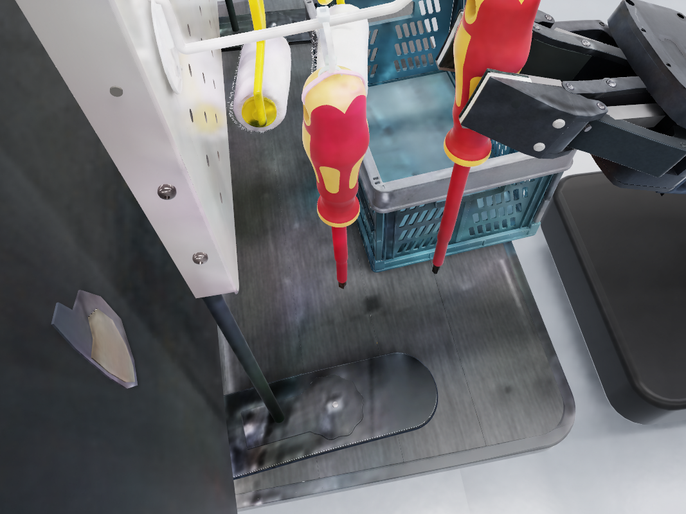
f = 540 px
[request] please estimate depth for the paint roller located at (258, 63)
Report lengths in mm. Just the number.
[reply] 387
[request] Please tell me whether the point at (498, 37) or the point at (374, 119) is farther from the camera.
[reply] point at (374, 119)
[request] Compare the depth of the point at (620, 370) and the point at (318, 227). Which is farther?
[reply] point at (620, 370)
